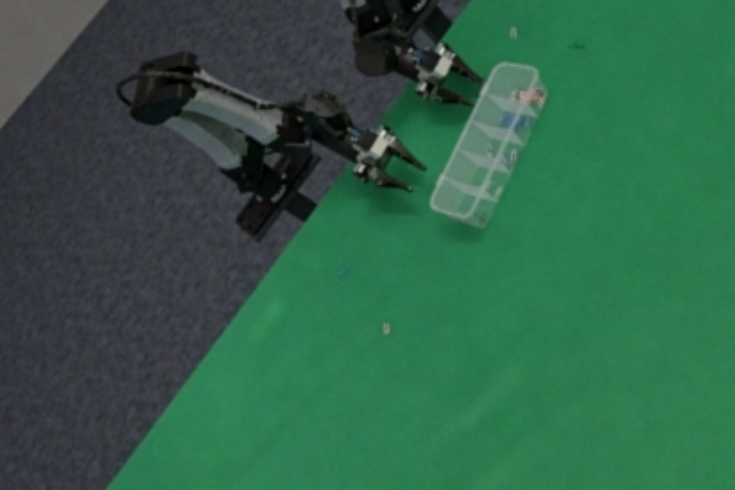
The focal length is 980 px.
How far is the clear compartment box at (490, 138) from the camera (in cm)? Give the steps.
Real span ≈ 28.5 cm
Endpoints: (453, 218), (526, 64)
Apparent span = sqrt((526 - 453)^2 + (218 - 64)^2) = 170 px
Distance from the camera = focal length * real span / apparent span = 980 * 28.5 / 170 = 164.3 cm
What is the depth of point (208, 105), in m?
1.64
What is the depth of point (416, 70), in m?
1.71
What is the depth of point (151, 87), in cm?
164.6
